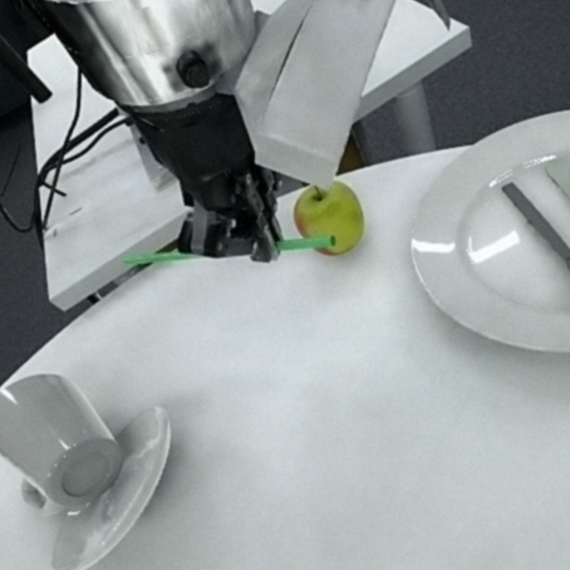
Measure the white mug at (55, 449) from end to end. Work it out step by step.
True size ≈ 12.9 cm
Edge pixels: (11, 384), (91, 502)
Size in the image = √((91 - 11)² + (502 - 384)²) = 143 px
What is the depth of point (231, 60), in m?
0.217
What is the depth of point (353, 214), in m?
0.455
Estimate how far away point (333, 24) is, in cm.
22.3
